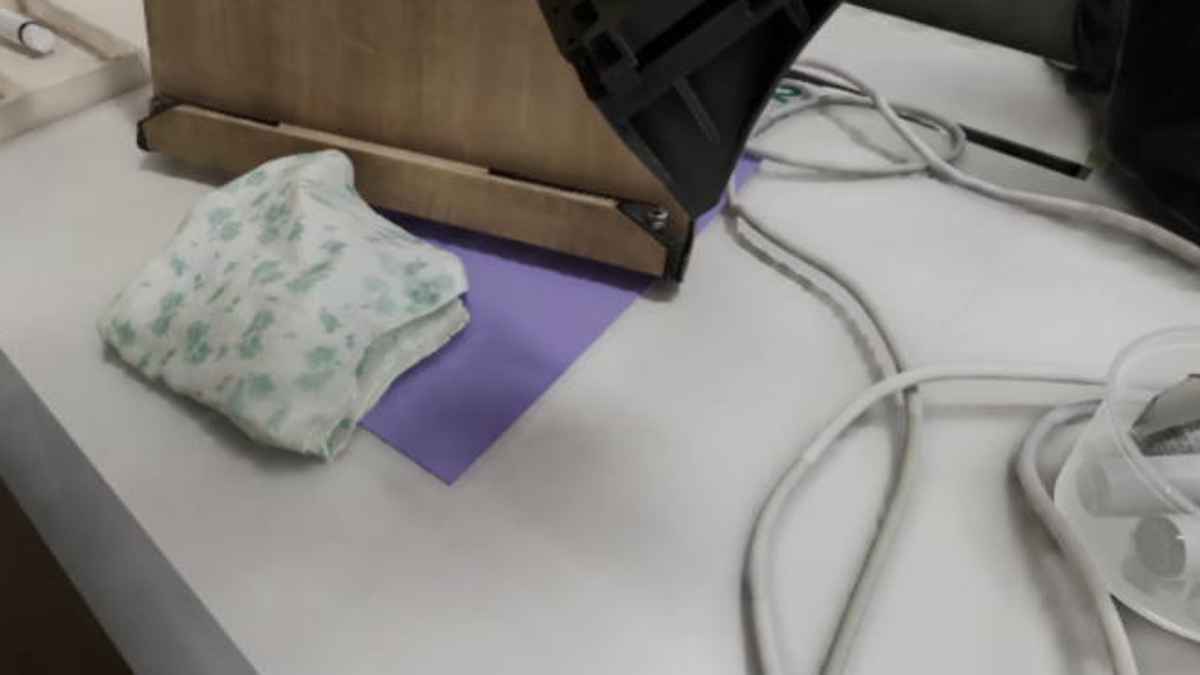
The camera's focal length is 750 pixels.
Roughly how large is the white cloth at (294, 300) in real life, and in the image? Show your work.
Physical size ≈ 14.2 cm
Edges: (202, 402), (375, 213)
Size in the image = √((375 - 202)² + (402 - 213)²) = 256 px
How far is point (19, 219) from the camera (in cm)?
50.6
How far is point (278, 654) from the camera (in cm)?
29.7
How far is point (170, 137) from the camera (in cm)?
51.9
